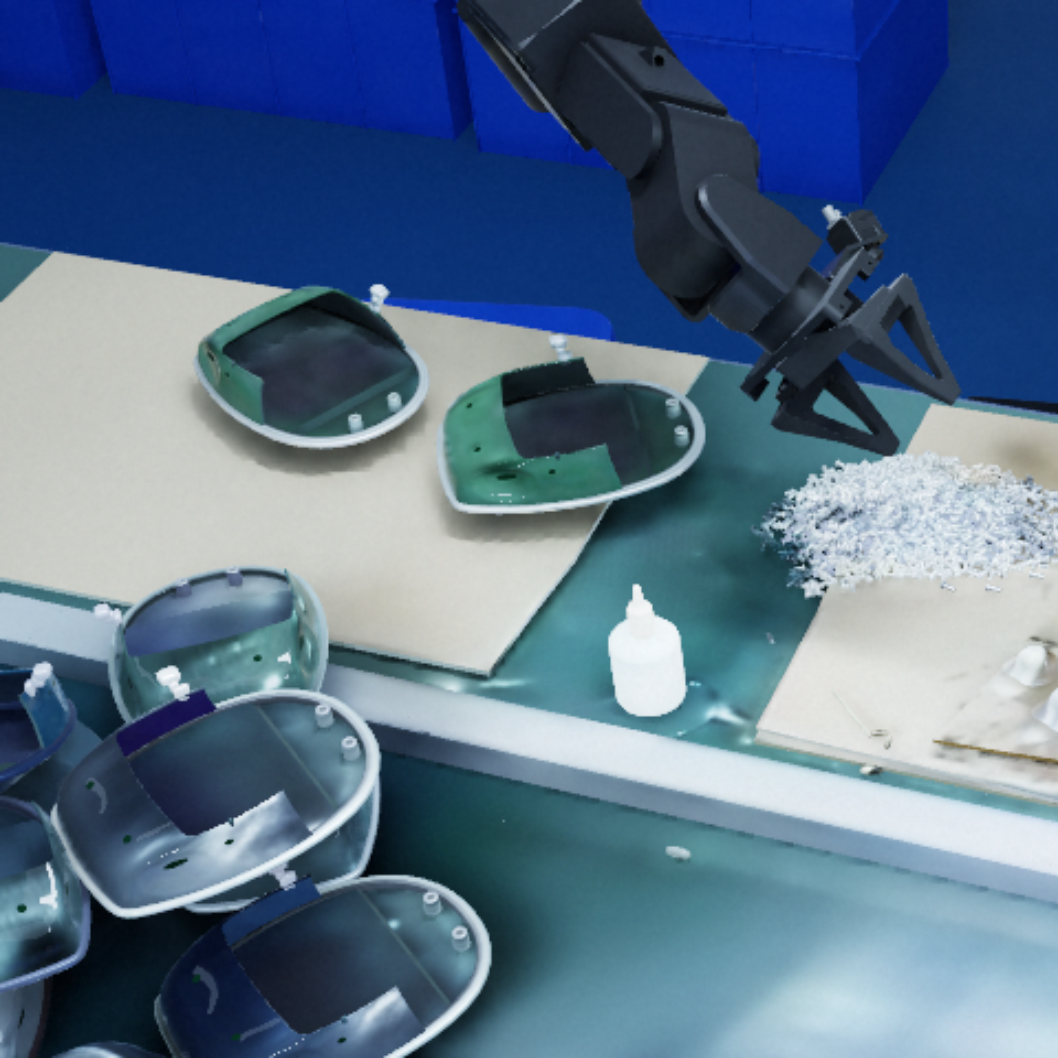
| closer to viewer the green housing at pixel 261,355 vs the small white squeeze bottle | The small white squeeze bottle. |
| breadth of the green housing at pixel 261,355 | 0.14 metres. |
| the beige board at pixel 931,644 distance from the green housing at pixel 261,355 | 0.59 metres. |
